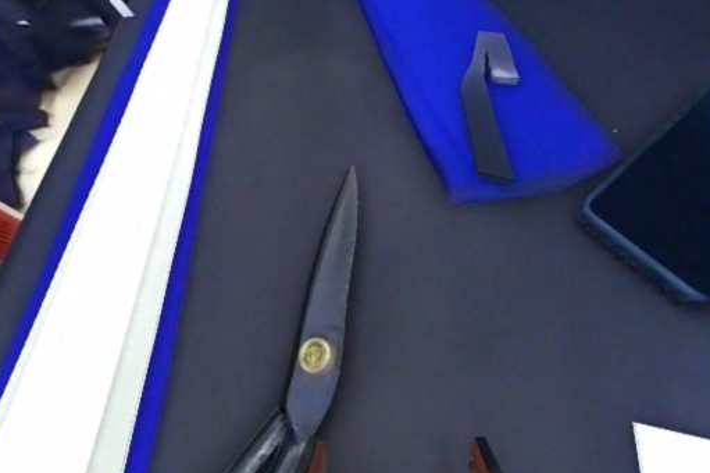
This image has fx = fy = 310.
<question>What's the hand-relative offset to the spot at (541,189)?</question>
<answer>right by 9.5 cm, up by 10.4 cm and forward by 9.0 cm</answer>
<question>Would lining up on the long white strip seen at (63,420) mean heading right?</question>
<answer>no</answer>
<question>left or right for the black scissors seen at (298,408)</question>
<answer>left</answer>
<question>Give me the range from the camera to the black scissors seen at (298,408).</question>
<answer>14.5 cm</answer>
<question>For alignment with the spot at (127,431), what lateral step should the arm take?</question>
<answer>left by 13.1 cm</answer>
<question>How much does the wrist need to advance for the fingertips to be even with the long white strip seen at (63,420)?</question>
<answer>4.4 cm</answer>
